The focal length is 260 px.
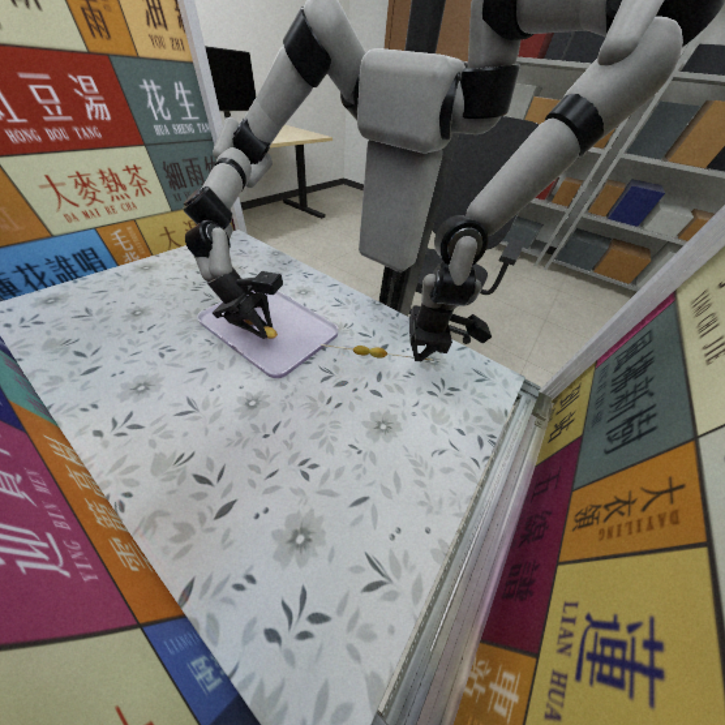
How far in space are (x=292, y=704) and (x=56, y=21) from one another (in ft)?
4.103

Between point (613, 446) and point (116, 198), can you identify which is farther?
point (116, 198)

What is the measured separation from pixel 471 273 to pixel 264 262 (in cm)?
72.6

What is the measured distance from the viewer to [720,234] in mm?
366

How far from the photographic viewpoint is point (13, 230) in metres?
0.644

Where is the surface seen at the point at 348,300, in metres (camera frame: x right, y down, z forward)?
(-0.040, -0.180, 0.779)

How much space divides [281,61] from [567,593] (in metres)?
0.951

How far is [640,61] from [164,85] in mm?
1042

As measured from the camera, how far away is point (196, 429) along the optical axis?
0.470 metres

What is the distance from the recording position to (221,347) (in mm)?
609

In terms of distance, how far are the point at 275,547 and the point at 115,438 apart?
0.337 metres

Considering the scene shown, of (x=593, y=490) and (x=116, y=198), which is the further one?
(x=116, y=198)

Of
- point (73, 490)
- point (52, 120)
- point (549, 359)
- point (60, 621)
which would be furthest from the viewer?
point (549, 359)

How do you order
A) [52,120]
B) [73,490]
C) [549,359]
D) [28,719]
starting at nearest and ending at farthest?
[28,719]
[73,490]
[52,120]
[549,359]

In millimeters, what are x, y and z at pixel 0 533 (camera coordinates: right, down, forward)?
(-276, 132, 198)

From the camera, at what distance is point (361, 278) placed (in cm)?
230.2

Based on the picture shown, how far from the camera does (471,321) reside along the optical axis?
0.478 meters

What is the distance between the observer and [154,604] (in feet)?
0.933

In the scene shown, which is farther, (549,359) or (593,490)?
(549,359)

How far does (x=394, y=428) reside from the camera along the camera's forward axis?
509mm

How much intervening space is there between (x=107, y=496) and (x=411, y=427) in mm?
498

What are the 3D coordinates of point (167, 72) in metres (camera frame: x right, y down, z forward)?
(-0.525, -0.779, 0.722)

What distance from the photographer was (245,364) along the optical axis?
582 mm
